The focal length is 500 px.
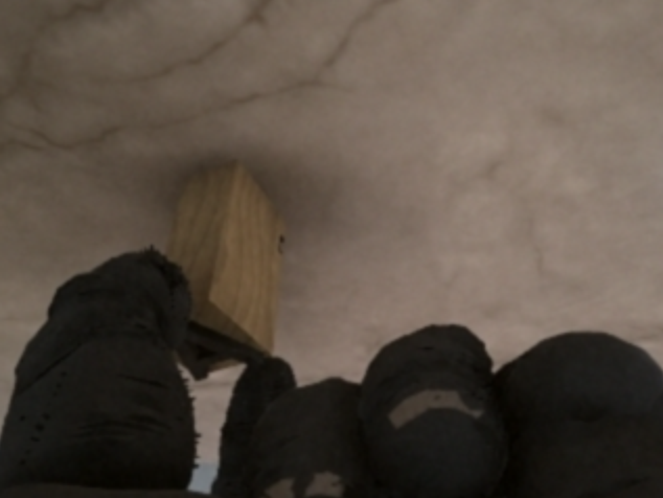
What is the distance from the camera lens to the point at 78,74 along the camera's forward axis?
0.131 meters

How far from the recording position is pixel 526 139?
140mm

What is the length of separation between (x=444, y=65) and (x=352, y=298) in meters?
0.092

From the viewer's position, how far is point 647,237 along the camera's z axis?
16.6 cm

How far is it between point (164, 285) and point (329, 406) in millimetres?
42

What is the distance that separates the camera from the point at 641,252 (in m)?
0.171

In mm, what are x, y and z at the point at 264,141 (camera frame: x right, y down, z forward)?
(-18, -28, 143)

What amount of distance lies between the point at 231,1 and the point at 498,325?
15.0cm

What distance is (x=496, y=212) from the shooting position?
0.159m

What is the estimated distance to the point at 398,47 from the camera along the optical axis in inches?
4.88

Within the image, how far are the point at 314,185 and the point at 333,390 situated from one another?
0.093 meters

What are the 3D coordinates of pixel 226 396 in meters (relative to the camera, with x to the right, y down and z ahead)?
(-0.052, 0.075, 0.249)

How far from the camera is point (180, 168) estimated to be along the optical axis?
0.493ft

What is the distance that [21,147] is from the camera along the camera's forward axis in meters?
0.146

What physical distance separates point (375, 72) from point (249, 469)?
99 mm

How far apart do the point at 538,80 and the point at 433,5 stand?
3.3 centimetres

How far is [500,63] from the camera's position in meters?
0.126

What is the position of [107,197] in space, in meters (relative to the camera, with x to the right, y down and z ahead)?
(-0.066, -0.014, 0.158)
